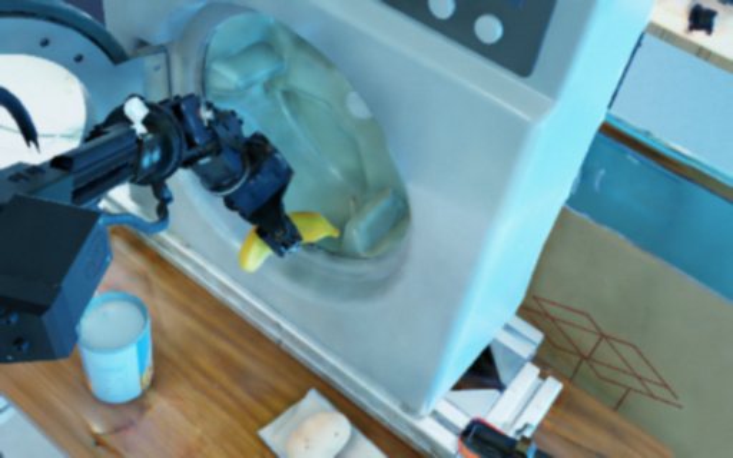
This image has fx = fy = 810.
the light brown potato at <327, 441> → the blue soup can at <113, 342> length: 0.199 m
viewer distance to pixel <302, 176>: 0.789 m
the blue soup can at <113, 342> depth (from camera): 0.680 m
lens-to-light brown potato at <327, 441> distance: 0.690 m
